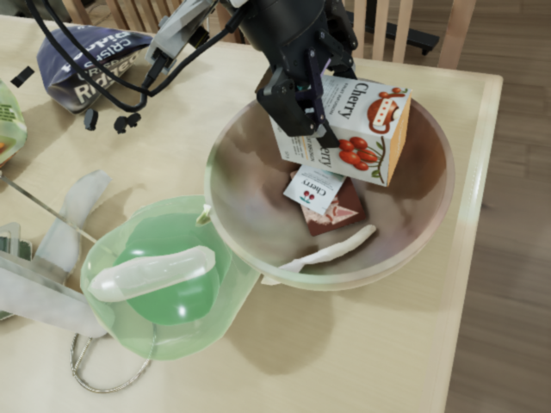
- sensor-to-chair at (452, 46) distance: 688 mm
- the white curved strip at (332, 252) depth beyond the translucent green container at (168, 296): 104 mm
- excess range of the point at (523, 106) relative to the point at (297, 83): 1103 mm
- the point at (99, 125) z distance from camera: 698 mm
- the point at (531, 36) camera distance: 1609 mm
- the point at (373, 69) distance from lens: 645 mm
- the point at (410, 122) depth value: 448 mm
